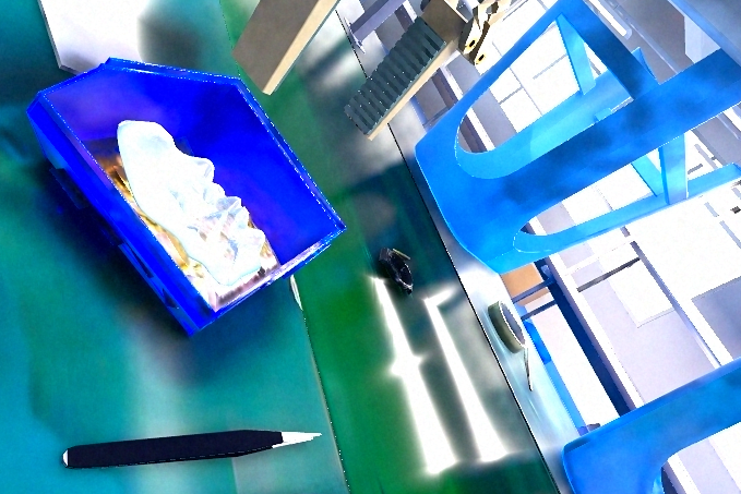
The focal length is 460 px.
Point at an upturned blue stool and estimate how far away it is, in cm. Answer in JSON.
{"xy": [553, 153], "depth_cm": 69.0}
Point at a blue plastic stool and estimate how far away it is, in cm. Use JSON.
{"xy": [614, 469], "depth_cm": 56.7}
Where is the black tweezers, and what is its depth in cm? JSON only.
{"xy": [105, 459], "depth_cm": 15.9}
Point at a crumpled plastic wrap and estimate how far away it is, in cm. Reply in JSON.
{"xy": [159, 180], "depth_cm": 20.0}
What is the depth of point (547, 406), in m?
0.728
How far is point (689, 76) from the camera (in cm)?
59.1
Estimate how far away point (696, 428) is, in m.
0.524
